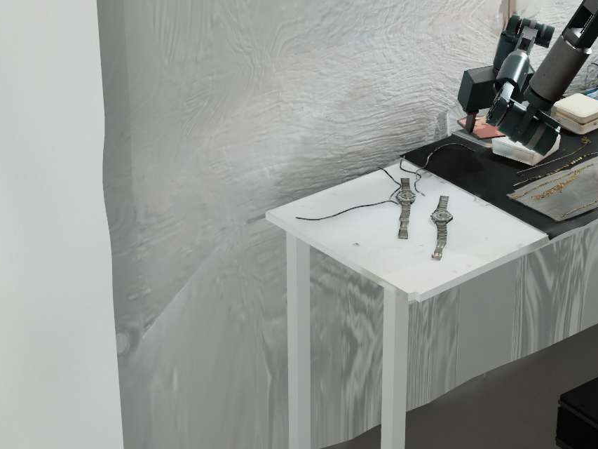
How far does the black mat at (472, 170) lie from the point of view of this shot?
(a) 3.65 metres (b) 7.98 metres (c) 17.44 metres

a

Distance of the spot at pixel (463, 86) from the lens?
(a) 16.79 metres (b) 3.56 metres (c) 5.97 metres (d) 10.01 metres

b

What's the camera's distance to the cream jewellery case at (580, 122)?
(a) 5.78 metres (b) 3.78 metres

b

